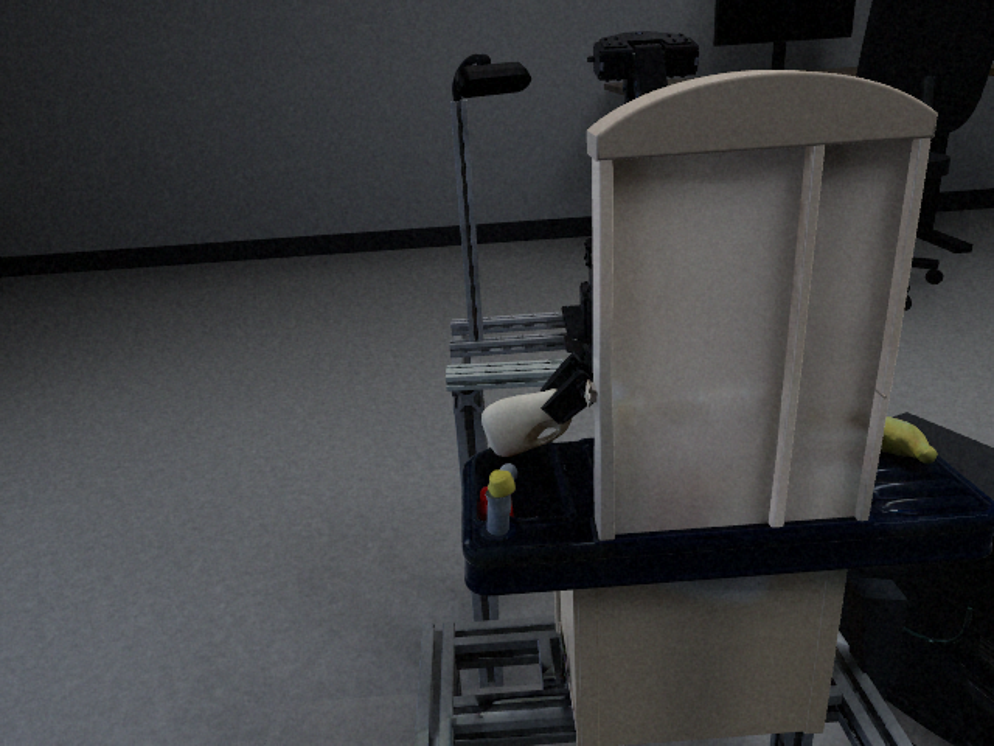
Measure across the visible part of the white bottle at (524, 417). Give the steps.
Actual size ~ 5.5 cm
Edge pixels: (517, 396), (536, 447)
Size in the image = sqrt((536 - 517)**2 + (447 - 396)**2) = 54 px
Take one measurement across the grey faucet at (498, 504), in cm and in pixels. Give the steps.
Actual size ~ 6.4 cm
Edge pixels: (494, 534), (504, 464)
Size in the image = sqrt((504 - 494)**2 + (534 - 464)**2) = 71 px
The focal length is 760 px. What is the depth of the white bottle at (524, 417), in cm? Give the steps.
Depth = focal length * actual size / size in the image = 760 * 5.5 / 54 = 77.4 cm
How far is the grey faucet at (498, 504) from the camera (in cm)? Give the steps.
Depth = focal length * actual size / size in the image = 760 * 6.4 / 71 = 68.5 cm
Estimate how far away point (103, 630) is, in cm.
136.4
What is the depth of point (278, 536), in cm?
159.8
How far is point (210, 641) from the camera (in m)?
1.321
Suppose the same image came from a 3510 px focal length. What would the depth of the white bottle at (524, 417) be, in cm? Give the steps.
Depth = focal length * actual size / size in the image = 3510 * 5.5 / 54 = 357.5 cm
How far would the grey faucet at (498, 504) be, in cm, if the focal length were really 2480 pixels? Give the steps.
Depth = focal length * actual size / size in the image = 2480 * 6.4 / 71 = 223.5 cm
